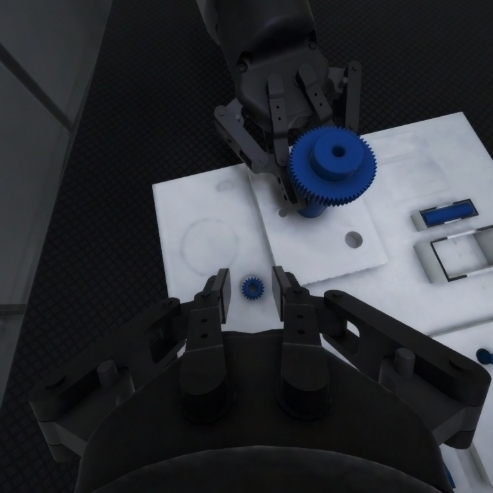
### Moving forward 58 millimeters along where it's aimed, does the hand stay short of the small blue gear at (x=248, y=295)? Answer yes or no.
No.

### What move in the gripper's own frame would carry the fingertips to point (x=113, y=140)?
It's 175 millimeters left, 125 millimeters up and 159 millimeters forward in the gripper's frame.

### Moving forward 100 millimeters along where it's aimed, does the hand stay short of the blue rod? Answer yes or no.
No.

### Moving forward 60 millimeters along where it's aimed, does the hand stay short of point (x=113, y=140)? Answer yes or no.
Yes.

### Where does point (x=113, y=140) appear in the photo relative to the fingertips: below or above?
Point (x=113, y=140) appears above the fingertips in the photo.

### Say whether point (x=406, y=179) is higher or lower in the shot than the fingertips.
In the shot, point (x=406, y=179) appears higher than the fingertips.

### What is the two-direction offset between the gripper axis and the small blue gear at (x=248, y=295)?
Left by 1 millimeter; down by 34 millimeters.

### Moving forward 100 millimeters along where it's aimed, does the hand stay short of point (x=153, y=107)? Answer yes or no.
Yes.

